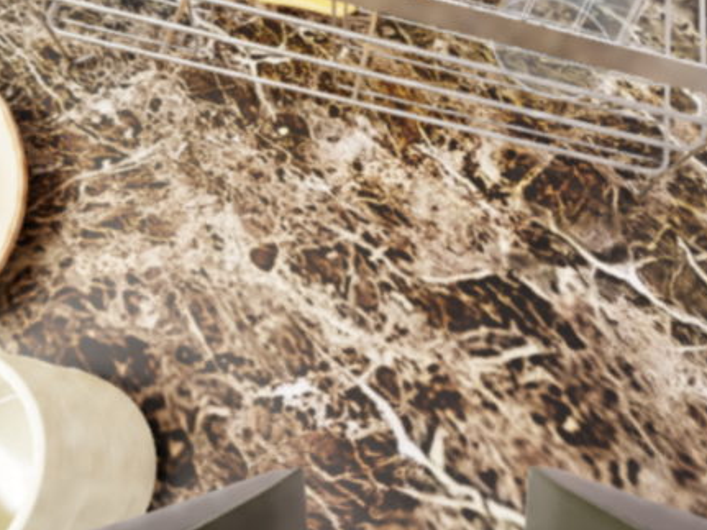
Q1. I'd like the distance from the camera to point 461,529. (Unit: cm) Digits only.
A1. 22.8

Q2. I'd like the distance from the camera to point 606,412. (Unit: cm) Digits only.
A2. 25.3

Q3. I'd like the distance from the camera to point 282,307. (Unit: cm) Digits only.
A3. 27.8

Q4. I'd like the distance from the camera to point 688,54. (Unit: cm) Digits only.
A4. 36.4

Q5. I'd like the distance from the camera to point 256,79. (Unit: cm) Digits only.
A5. 30.5

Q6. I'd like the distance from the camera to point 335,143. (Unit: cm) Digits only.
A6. 32.3

